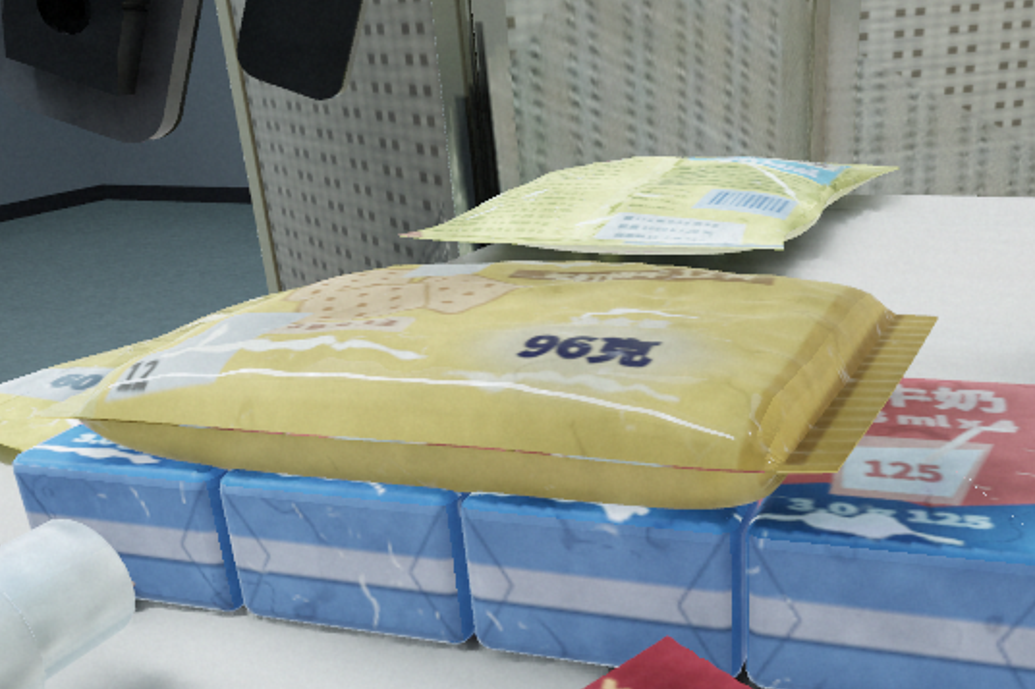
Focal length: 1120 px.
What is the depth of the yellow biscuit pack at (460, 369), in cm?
21.0
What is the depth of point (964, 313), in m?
0.388
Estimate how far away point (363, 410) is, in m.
0.192
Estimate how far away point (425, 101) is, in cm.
73.9
